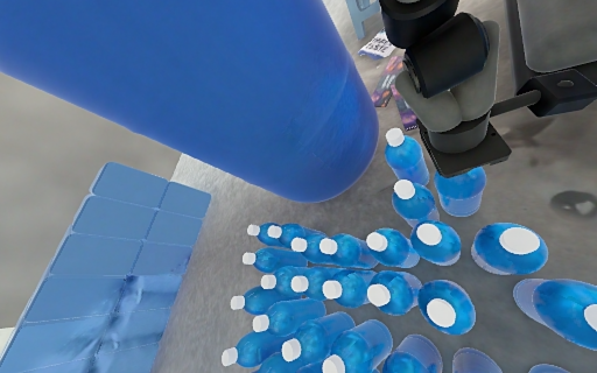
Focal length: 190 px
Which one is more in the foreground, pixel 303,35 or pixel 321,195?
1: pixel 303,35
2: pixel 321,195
1: pixel 303,35
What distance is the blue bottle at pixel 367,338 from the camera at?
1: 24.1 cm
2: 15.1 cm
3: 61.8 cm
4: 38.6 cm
4: 38.6 cm
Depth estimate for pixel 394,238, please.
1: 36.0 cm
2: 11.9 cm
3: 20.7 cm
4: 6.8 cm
1: 36.0 cm
